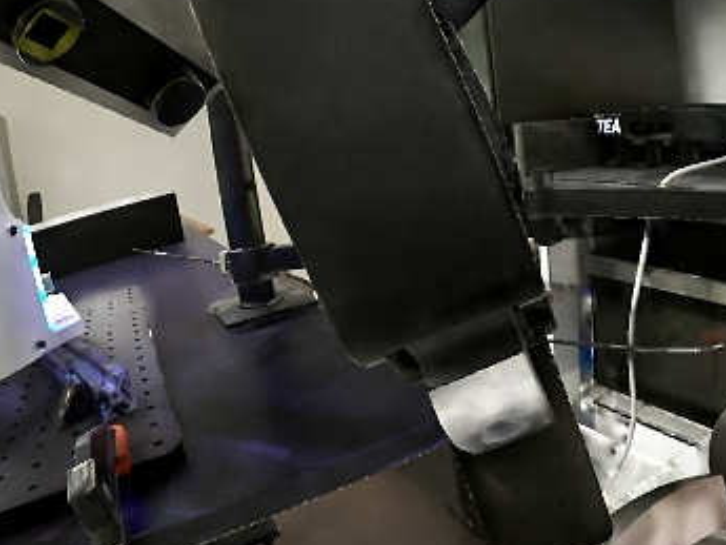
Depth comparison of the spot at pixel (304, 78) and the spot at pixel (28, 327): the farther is the spot at pixel (28, 327).
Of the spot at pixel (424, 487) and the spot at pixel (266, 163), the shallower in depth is the spot at pixel (266, 163).
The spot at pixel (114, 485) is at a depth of 22.6 cm.
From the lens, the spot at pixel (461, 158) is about 6.4 cm away.
